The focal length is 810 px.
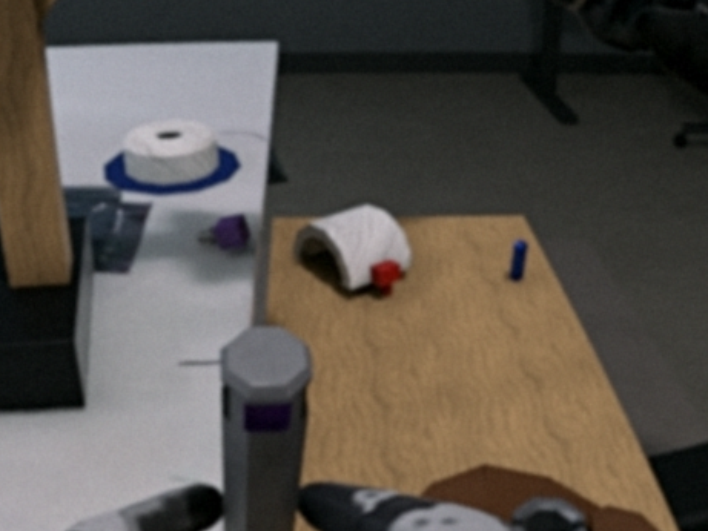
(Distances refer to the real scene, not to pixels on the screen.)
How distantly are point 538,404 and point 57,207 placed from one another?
328 mm

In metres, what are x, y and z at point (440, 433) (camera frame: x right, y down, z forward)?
(0.055, 0.105, 0.495)

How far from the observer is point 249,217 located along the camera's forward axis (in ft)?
1.80

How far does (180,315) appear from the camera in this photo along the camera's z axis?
43.9 centimetres

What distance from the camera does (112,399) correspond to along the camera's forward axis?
1.218 ft

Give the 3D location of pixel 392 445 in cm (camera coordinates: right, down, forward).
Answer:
(2.5, 11.0, 48.5)

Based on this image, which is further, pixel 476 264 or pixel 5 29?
pixel 476 264

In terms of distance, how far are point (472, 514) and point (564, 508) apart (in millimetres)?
150

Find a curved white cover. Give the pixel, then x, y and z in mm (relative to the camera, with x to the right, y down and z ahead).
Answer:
[366, 246], at (9, -15, 626)

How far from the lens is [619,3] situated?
60.4cm

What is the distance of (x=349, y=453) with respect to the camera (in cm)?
47.7

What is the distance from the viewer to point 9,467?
1.062 feet

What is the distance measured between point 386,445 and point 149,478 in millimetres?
189

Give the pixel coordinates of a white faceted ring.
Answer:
(149,155)

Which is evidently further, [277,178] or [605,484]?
[277,178]

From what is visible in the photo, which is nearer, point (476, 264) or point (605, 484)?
point (605, 484)

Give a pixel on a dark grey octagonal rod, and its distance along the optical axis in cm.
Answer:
(280, 401), 15.2 cm

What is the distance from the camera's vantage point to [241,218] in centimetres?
50.1

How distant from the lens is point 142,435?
0.35 meters

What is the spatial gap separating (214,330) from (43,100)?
15.6cm
